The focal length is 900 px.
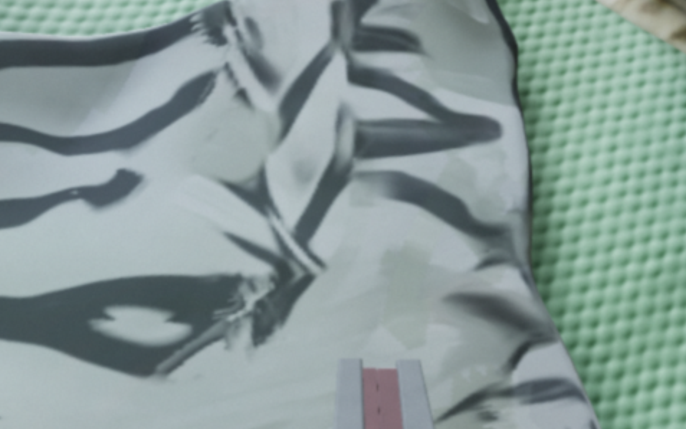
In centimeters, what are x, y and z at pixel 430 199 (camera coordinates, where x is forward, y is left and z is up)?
(26.9, -2.6, 0.4)

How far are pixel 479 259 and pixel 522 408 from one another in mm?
45

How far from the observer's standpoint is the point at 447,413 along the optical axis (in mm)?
239

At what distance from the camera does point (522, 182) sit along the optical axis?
0.280 m

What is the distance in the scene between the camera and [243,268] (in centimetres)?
25.4

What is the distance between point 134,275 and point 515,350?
110mm

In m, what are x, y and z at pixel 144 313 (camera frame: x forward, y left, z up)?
(0.247, 0.055, -0.027)

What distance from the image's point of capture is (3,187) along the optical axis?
0.912 ft

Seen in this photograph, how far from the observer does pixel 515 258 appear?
10.50 inches

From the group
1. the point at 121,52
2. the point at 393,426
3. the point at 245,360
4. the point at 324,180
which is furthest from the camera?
the point at 121,52

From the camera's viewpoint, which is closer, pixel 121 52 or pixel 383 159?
pixel 383 159

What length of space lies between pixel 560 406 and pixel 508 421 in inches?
0.64

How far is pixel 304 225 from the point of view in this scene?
0.261 metres

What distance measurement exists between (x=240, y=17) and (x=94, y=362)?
0.409 ft

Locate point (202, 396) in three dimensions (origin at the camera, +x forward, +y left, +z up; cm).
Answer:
(23.5, 3.7, -4.8)

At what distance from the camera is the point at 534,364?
0.251m

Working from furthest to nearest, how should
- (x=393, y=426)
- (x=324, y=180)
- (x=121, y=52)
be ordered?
(x=121, y=52), (x=324, y=180), (x=393, y=426)

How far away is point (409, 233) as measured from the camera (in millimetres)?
263

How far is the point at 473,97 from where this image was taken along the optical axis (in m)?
0.291

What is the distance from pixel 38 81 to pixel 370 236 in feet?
0.397

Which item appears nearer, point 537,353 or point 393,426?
point 393,426

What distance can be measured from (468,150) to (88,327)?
12.5cm
